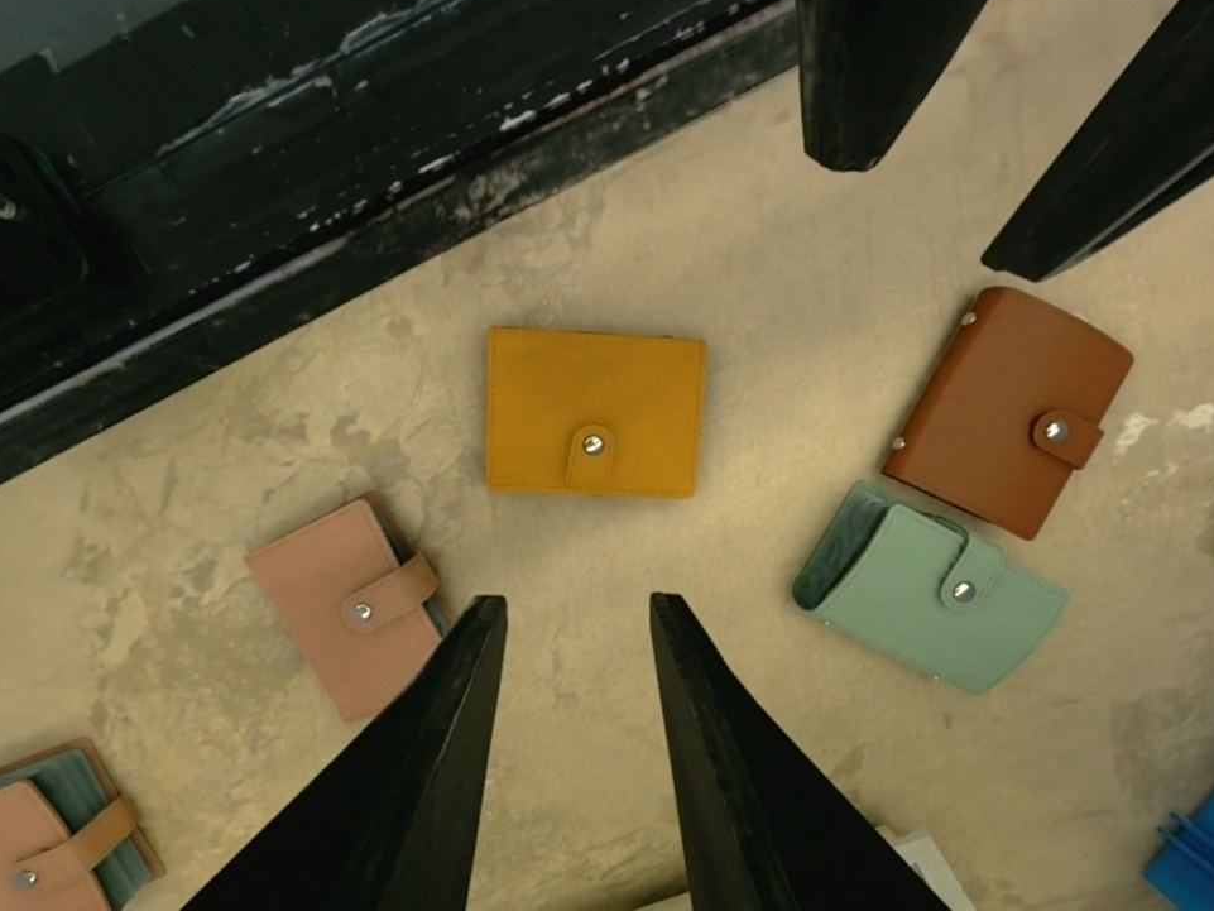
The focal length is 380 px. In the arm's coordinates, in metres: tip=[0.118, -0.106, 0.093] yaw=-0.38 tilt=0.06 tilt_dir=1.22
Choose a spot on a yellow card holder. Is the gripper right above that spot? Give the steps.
Yellow card holder: at (595, 441)
Spot straight below the gripper: (581, 504)
Error right in the image ≈ 0.007 m
Error up in the image ≈ 0.039 m
Image right, in the arm's axes = (cos(yaw), sin(yaw)) = (cos(-0.38), sin(-0.38)) = (0.929, -0.371)
Image up, in the arm's axes = (-sin(yaw), cos(yaw)) = (0.371, 0.929)
Move = error right × image right + error up × image up = 0.007 × (0.929, -0.371) + 0.039 × (0.371, 0.929) = (0.021, 0.034) m
New position = tip + move = (0.118, -0.106) + (0.021, 0.034) = (0.139, -0.072) m
Distance to move = √(0.021² + 0.034²) = 0.040 m
Lined up (within 0.02 m)? 0.040 ≥ 0.02, so no
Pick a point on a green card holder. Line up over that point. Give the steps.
Green card holder: at (852, 573)
Spot straight below the gripper: (581, 504)
Error right in the image ≈ 0.132 m
Error up in the image ≈ -0.026 m
Image right, in the arm's axes = (cos(yaw), sin(yaw)) = (cos(-0.38), sin(-0.38)) = (0.929, -0.371)
Image up, in the arm's axes = (-sin(yaw), cos(yaw)) = (0.371, 0.929)
Move = error right × image right + error up × image up = 0.132 × (0.929, -0.371) + (-0.026) × (0.371, 0.929) = (0.113, -0.073) m
New position = tip + move = (0.118, -0.106) + (0.113, -0.073) = (0.231, -0.179) m
Distance to move = √(0.113² + (-0.073)²) = 0.135 m
Lined up already (within 0.02 m)? 0.135 ≥ 0.02, so no
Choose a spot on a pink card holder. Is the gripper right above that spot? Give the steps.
Pink card holder: at (70, 824)
Spot straight below the gripper: (581, 504)
Error right in the image ≈ -0.288 m
Error up in the image ≈ -0.179 m
Image right, in the arm's axes = (cos(yaw), sin(yaw)) = (cos(-0.38), sin(-0.38)) = (0.929, -0.371)
Image up, in the arm's axes = (-sin(yaw), cos(yaw)) = (0.371, 0.929)
Move = error right × image right + error up × image up = -0.288 × (0.929, -0.371) + (-0.179) × (0.371, 0.929) = (-0.334, -0.059) m
New position = tip + move = (0.118, -0.106) + (-0.334, -0.059) = (-0.216, -0.165) m
Distance to move = √((-0.334)² + (-0.059)²) = 0.339 m
Lined up (within 0.02 m)? 0.339 ≥ 0.02, so no
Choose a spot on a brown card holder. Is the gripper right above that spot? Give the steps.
Brown card holder: at (989, 463)
Spot straight below the gripper: (581, 504)
Error right in the image ≈ 0.204 m
Error up in the image ≈ 0.026 m
Image right, in the arm's axes = (cos(yaw), sin(yaw)) = (cos(-0.38), sin(-0.38)) = (0.929, -0.371)
Image up, in the arm's axes = (-sin(yaw), cos(yaw)) = (0.371, 0.929)
Move = error right × image right + error up × image up = 0.204 × (0.929, -0.371) + 0.026 × (0.371, 0.929) = (0.199, -0.052) m
New position = tip + move = (0.118, -0.106) + (0.199, -0.052) = (0.317, -0.158) m
Distance to move = √(0.199² + (-0.052)²) = 0.206 m
Lined up (within 0.02 m)? 0.206 ≥ 0.02, so no
